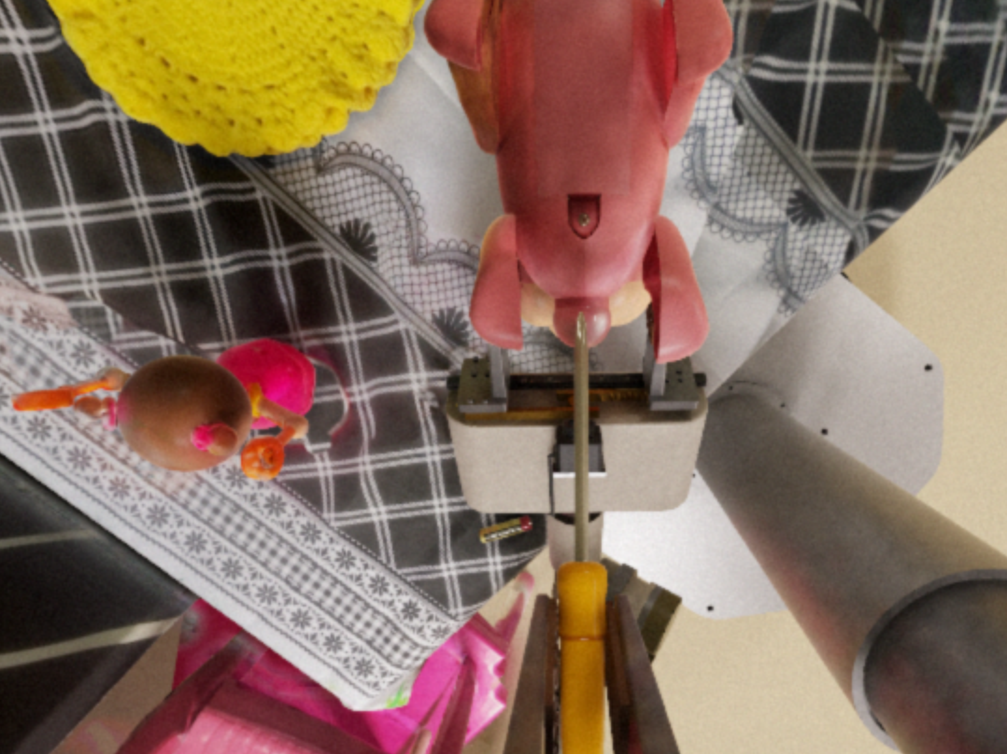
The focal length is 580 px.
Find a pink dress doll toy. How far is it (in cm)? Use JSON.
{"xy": [213, 405], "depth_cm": 37.4}
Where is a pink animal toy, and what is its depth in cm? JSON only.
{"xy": [636, 254], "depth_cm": 20.8}
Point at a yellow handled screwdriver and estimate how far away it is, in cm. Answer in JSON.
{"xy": [581, 667], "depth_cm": 16.7}
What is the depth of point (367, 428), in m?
0.530
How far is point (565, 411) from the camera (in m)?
0.320
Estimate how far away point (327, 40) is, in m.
0.433
